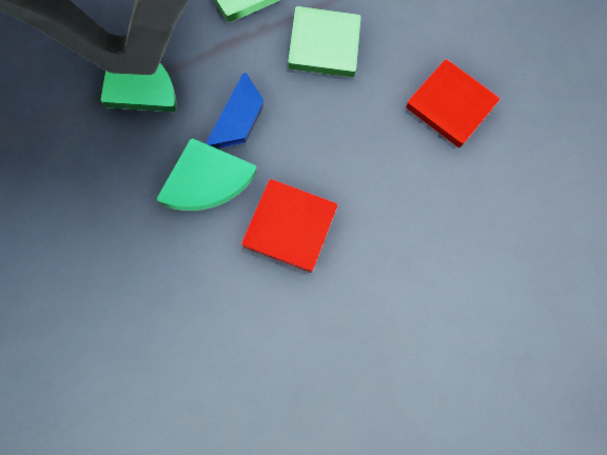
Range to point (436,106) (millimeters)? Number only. 194
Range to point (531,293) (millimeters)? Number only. 179
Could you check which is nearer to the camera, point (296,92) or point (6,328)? point (6,328)
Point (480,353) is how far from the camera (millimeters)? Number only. 173
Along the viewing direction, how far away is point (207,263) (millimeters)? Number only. 179
